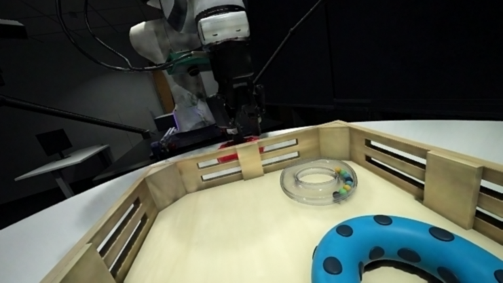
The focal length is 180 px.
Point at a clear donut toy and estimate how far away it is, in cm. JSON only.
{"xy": [291, 173], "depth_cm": 21.7}
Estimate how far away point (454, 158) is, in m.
0.130
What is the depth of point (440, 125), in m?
0.314
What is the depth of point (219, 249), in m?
0.161
